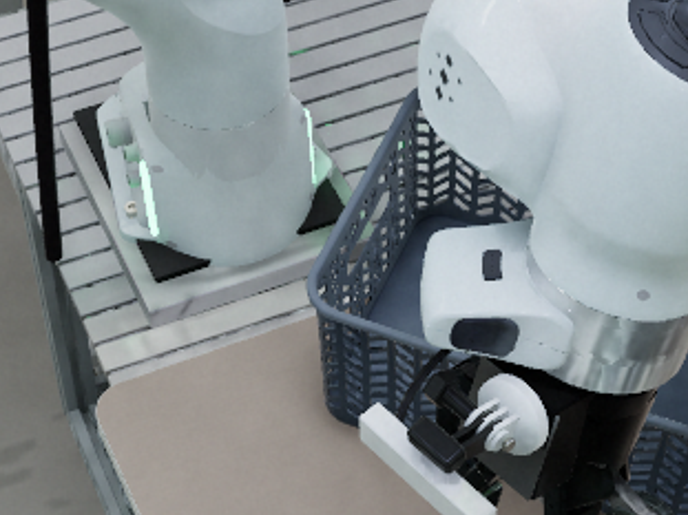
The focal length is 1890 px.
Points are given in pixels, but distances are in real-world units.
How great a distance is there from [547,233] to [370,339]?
343 millimetres

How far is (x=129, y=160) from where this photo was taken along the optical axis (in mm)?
1520

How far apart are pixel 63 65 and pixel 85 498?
29.65 inches

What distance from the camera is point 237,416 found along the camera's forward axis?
4.192 ft

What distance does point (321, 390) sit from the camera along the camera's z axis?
129.2 cm

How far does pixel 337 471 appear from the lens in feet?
4.098

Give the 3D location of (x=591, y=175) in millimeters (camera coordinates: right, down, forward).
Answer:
(105, -34, 807)

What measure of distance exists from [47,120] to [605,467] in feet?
2.200

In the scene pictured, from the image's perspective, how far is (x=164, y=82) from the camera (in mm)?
1414

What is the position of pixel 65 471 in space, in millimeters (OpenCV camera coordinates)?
(-346, 266, 2320)

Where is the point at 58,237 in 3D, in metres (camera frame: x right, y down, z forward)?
(-0.229, -0.016, 1.514)

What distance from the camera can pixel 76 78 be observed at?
1.698 metres

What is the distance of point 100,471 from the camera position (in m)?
2.171

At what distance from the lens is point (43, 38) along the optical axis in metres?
1.414

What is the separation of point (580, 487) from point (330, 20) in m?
0.883

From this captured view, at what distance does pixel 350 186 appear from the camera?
161.5 centimetres
